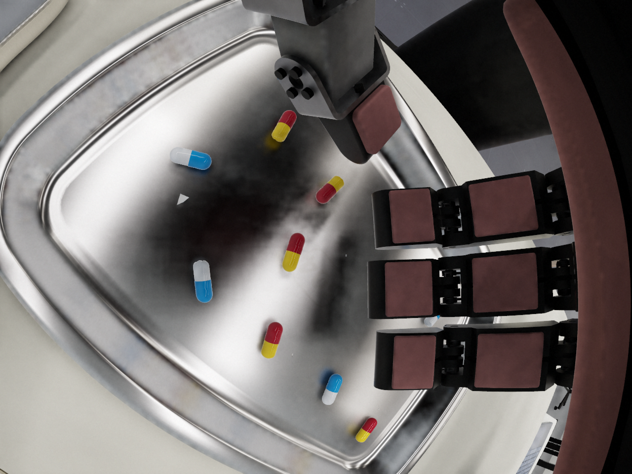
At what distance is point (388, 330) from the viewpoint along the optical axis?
12.7 centimetres

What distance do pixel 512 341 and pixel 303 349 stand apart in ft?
0.339

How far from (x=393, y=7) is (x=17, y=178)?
5.678 feet

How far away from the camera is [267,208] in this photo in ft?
0.467

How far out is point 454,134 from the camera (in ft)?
0.707

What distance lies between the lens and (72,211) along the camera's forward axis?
0.325 ft

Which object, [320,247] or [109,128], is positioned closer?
[109,128]

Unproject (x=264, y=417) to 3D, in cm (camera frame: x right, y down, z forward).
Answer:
(-2.8, 9.8, 13.8)

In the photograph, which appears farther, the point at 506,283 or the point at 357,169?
the point at 357,169

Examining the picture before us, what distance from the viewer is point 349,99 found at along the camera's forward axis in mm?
95

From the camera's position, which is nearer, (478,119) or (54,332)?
(54,332)

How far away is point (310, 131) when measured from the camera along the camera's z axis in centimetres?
15.4

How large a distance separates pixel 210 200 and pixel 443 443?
0.937 feet

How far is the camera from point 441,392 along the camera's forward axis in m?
0.188

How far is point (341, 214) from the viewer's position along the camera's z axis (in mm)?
162

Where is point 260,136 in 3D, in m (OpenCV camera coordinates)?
(-0.028, -0.051, 0.141)

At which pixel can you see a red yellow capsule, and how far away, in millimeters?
(325,193), 147 millimeters

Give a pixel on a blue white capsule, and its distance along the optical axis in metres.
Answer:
[331, 392], 0.149 metres

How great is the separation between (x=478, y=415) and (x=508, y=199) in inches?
10.43
